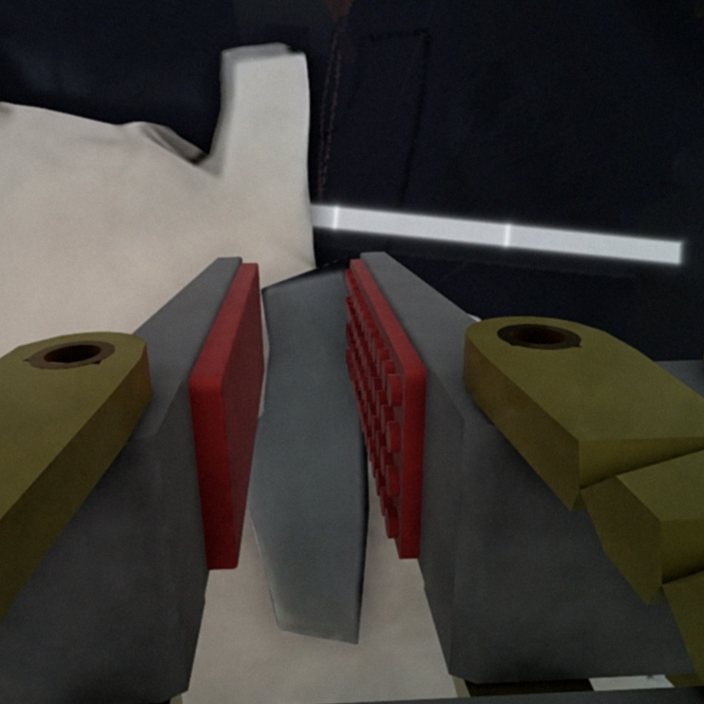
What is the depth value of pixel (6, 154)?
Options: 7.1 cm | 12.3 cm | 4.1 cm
12.3 cm
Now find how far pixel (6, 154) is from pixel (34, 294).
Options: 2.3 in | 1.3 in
1.3 in
